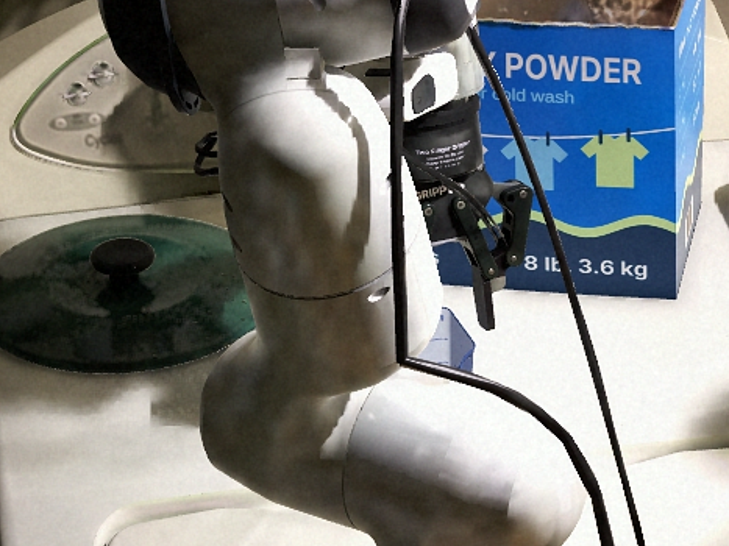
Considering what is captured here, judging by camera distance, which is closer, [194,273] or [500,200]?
[500,200]

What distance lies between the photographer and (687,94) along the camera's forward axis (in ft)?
8.96

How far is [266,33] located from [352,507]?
0.33 m

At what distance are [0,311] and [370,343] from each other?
0.82 m

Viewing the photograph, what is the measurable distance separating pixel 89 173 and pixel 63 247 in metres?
0.10

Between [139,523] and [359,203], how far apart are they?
67.4cm

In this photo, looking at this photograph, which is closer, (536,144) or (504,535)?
(504,535)

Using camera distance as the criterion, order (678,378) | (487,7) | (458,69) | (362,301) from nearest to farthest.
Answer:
(362,301)
(458,69)
(678,378)
(487,7)

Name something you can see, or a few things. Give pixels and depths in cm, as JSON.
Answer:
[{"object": "dark green round lid", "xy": [67, 315], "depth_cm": 274.0}]

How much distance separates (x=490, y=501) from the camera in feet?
6.73

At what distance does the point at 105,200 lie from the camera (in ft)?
9.58

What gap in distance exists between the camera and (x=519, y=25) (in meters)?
2.65

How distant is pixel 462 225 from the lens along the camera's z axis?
8.151ft

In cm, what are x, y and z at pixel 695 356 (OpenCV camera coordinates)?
(25.5, 6.4, 268.3)

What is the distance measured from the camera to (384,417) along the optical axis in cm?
208.3

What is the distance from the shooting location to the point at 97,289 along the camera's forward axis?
2.78 metres

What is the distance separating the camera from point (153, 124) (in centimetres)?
291.9

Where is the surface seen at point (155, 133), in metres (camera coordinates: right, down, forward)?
(-0.176, -0.117, 2.919)
